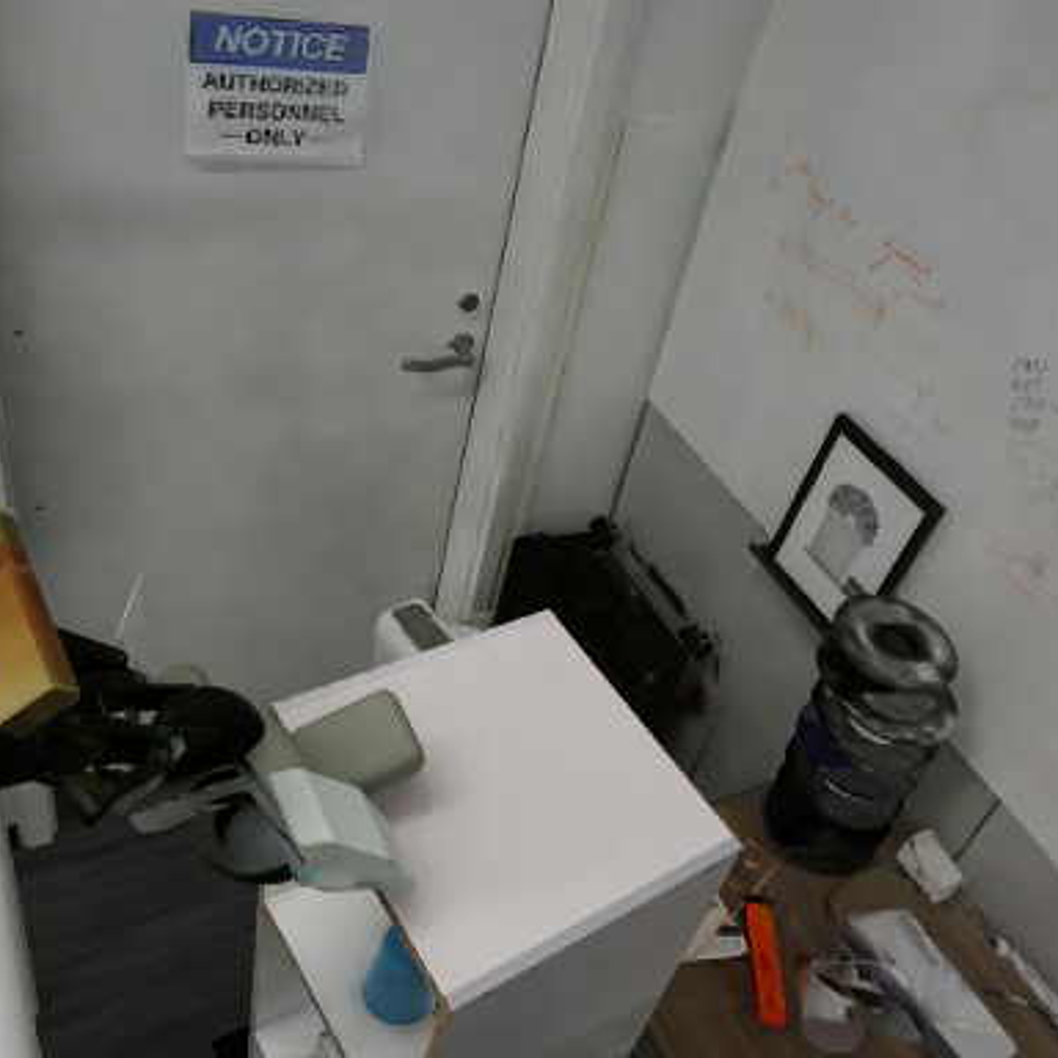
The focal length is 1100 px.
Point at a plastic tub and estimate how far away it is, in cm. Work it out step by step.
Pixel: (883, 938)
Endpoints: (895, 1013), (953, 967)
Apparent size = √((953 − 895)² + (1013 − 967)²) = 74 px
Actual size ≈ 11.2 cm
Distance from the camera = focal length × actual size ÷ apparent size = 1100 × 11.2 ÷ 74 = 166.5 cm
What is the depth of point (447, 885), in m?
0.858
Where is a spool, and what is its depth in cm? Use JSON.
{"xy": [899, 668], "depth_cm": 159.4}
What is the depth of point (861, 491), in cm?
186.3
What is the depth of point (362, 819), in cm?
76.1
